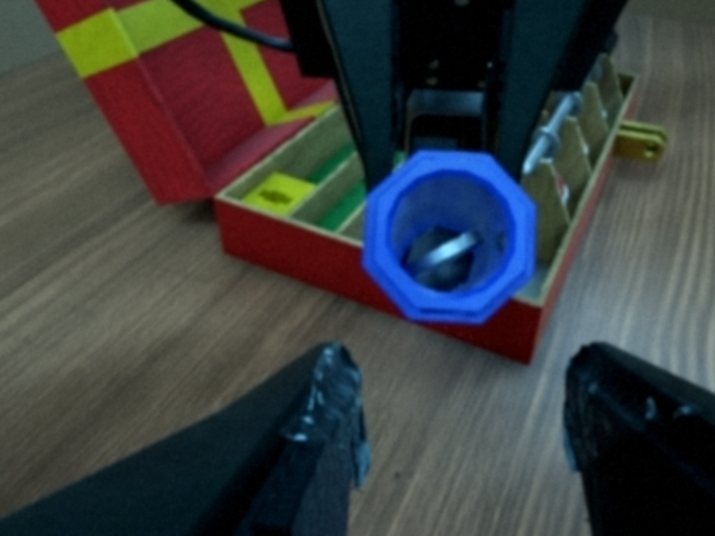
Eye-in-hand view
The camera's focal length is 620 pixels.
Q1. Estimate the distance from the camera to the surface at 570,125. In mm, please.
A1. Around 361 millimeters

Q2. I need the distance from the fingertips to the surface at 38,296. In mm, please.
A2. Around 307 millimeters

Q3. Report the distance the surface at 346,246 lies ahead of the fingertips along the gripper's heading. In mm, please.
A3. Around 197 millimeters

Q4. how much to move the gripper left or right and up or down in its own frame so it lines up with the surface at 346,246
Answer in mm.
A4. Left: 43 millimeters, down: 69 millimeters

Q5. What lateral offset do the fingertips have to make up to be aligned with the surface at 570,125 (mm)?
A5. Right: 82 millimeters

